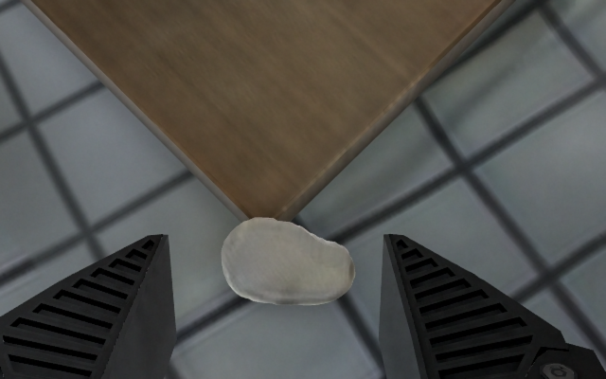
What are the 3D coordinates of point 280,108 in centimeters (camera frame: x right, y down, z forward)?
(-0.6, -2.1, 17.8)

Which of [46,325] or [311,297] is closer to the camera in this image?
[46,325]

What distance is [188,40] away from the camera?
18.4cm

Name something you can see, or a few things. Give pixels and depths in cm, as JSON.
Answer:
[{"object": "small white dough scrap", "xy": [290, 266], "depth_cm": 16.9}]

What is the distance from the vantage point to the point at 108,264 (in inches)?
5.39

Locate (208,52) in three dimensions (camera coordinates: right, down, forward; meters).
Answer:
(-0.025, -0.036, 0.183)

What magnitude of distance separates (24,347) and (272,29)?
106 mm

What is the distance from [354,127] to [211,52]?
0.142ft

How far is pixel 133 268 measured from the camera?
0.138 meters

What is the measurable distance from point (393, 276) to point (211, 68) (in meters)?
0.079

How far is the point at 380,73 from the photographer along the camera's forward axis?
18.1 centimetres

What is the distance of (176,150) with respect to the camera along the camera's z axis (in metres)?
0.182

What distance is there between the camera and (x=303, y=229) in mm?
168

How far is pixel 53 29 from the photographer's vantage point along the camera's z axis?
19.6cm

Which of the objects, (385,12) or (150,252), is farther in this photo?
(385,12)

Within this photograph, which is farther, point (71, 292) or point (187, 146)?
point (187, 146)

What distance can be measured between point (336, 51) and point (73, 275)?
0.296 feet

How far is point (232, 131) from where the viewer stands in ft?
0.579
